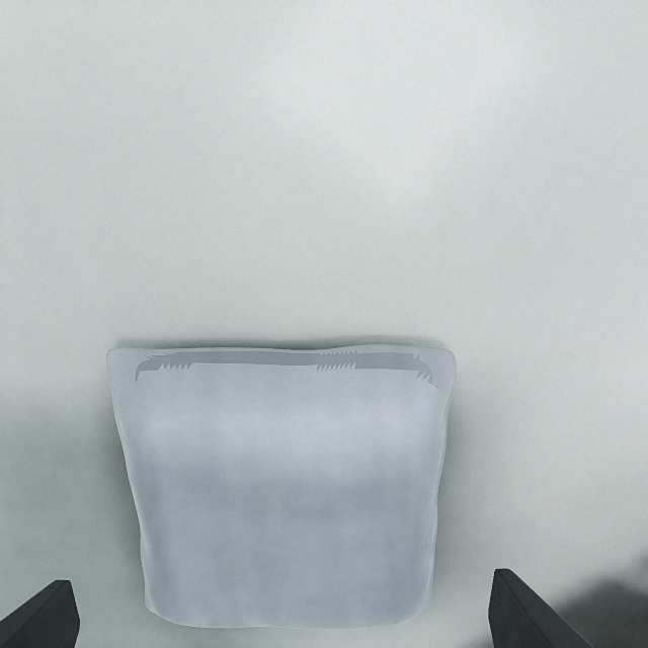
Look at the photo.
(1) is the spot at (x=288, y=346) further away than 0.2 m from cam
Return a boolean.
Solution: false
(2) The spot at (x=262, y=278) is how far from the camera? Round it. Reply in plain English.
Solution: In this image, the depth of the spot at (x=262, y=278) is roughly 0.13 m.
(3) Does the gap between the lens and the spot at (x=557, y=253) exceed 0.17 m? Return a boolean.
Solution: false
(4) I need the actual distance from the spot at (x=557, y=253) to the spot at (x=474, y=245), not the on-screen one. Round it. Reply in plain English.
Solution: The 3D distance between the spot at (x=557, y=253) and the spot at (x=474, y=245) comes to 0.02 m.
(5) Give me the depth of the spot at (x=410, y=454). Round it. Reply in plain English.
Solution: The spot at (x=410, y=454) sits 0.13 m from the camera.
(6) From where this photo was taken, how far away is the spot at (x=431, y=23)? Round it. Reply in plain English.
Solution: Measured from the camera, the spot at (x=431, y=23) is 0.11 m away.
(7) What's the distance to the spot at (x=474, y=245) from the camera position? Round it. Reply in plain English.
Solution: In camera coordinates, the spot at (x=474, y=245) has a depth of 0.13 m.
